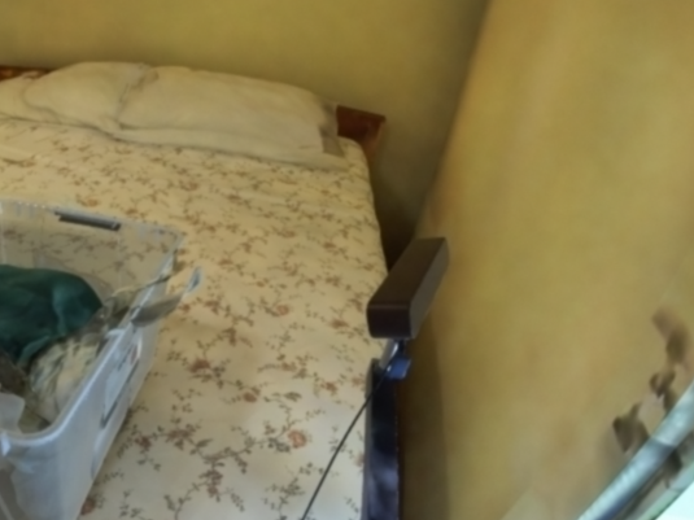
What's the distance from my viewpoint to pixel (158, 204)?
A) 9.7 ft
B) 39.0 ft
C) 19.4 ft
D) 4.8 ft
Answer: D) 4.8 ft
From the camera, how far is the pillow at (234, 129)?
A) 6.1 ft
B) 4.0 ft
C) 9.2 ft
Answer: A) 6.1 ft
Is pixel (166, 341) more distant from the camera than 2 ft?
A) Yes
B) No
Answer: A) Yes
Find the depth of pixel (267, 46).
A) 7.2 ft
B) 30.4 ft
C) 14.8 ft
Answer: A) 7.2 ft
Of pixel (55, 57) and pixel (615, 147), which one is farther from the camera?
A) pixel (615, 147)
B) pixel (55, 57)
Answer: B) pixel (55, 57)
